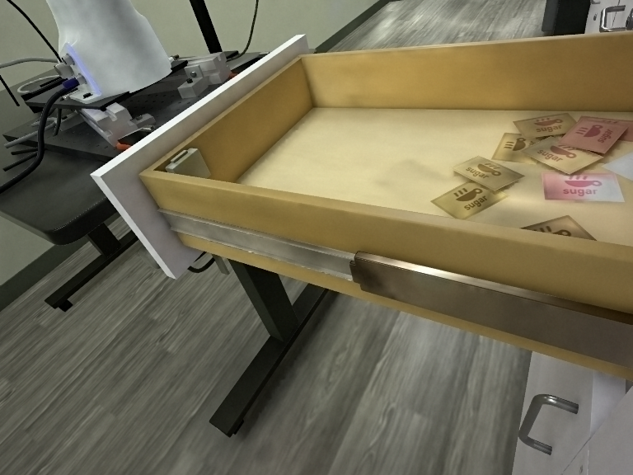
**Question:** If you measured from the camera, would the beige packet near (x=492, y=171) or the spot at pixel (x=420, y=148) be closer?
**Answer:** the beige packet near (x=492, y=171)

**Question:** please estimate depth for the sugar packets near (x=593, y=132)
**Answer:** 36.9 cm

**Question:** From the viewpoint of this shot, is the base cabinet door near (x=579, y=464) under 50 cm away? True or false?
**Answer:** true

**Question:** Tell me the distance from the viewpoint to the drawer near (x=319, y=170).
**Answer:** 45.6 cm

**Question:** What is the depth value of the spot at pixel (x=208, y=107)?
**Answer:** 43.6 cm

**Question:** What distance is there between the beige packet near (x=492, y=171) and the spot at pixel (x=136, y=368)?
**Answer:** 122.5 cm

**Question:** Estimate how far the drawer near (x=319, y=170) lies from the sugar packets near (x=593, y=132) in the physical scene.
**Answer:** 29.6 cm

